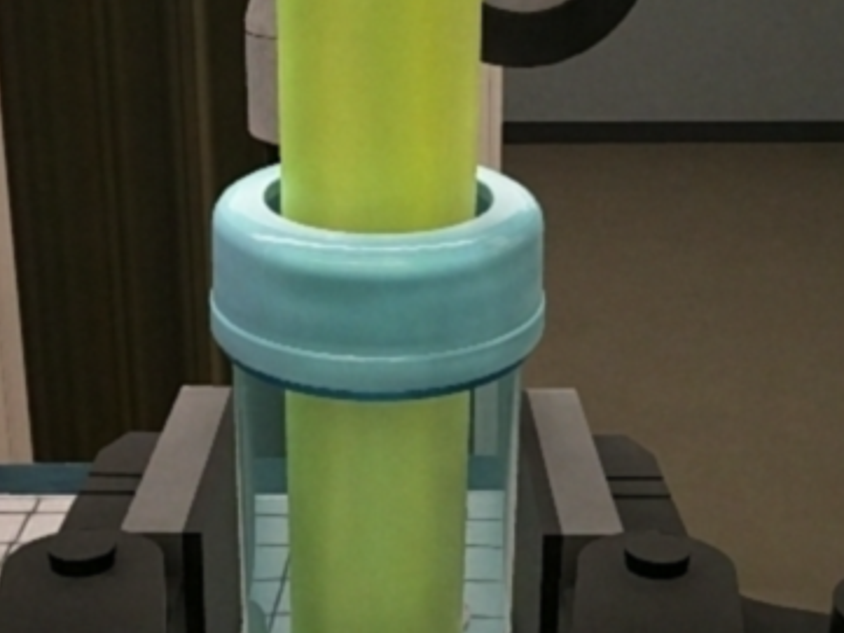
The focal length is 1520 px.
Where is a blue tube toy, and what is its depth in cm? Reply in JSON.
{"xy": [403, 332], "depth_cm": 12.6}
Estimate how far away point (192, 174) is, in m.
1.47
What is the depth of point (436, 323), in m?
0.13
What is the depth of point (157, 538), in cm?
12.2
